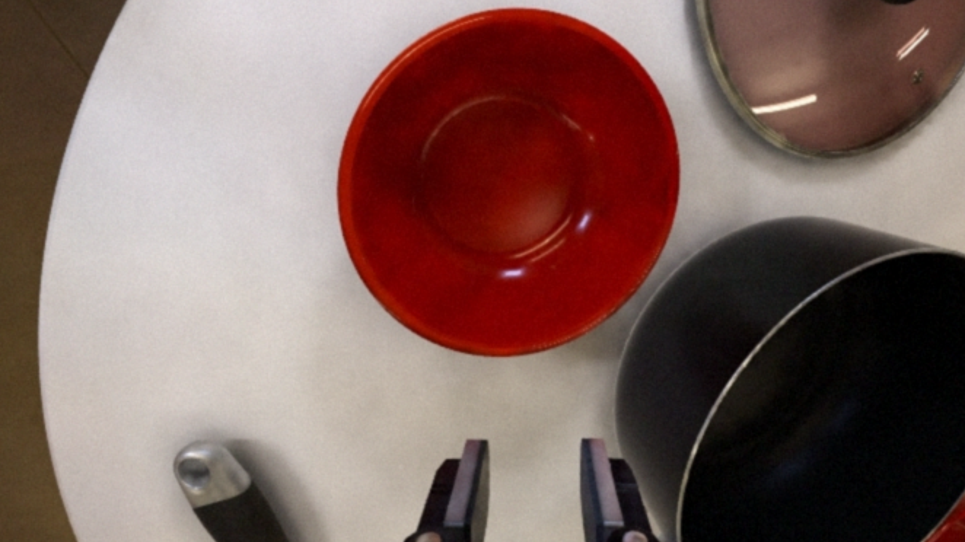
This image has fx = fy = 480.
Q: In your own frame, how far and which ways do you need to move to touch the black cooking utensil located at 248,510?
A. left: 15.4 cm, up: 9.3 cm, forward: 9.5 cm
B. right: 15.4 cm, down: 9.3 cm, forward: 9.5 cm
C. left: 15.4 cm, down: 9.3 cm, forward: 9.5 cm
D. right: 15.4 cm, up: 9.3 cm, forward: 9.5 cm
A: C.
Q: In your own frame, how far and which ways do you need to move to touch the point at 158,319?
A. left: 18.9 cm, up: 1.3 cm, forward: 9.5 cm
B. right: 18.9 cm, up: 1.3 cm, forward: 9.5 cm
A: A.
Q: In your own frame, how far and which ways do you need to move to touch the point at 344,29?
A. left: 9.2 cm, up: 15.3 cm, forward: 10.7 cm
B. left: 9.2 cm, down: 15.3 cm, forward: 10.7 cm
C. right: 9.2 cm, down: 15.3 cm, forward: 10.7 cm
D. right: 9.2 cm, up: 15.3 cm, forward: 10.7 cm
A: A.
